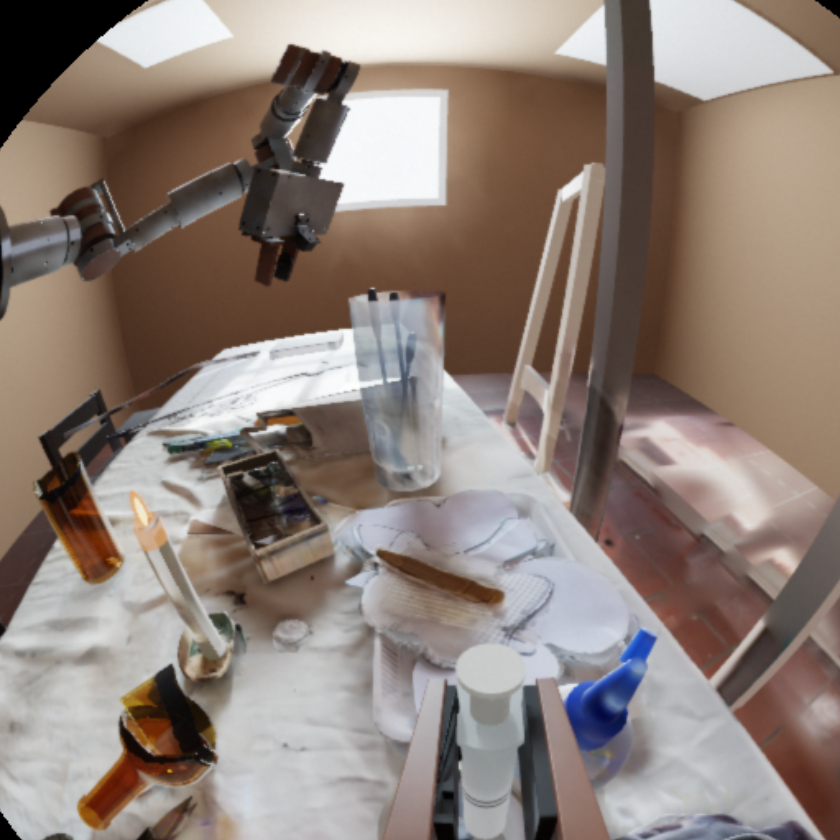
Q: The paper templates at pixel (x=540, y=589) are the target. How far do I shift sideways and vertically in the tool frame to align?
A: right 5.1 centimetres and down 10.7 centimetres
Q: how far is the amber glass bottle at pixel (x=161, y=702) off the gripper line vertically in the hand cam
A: down 10.7 centimetres
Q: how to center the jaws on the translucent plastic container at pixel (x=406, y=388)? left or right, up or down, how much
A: left 8.6 centimetres and up 6.6 centimetres
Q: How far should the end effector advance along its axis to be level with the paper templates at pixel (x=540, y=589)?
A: 24.8 centimetres
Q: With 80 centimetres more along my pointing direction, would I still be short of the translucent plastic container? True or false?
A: false
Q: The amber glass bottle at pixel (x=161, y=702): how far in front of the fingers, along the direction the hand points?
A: 6.4 centimetres
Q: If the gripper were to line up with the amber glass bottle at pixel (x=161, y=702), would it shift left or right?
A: left
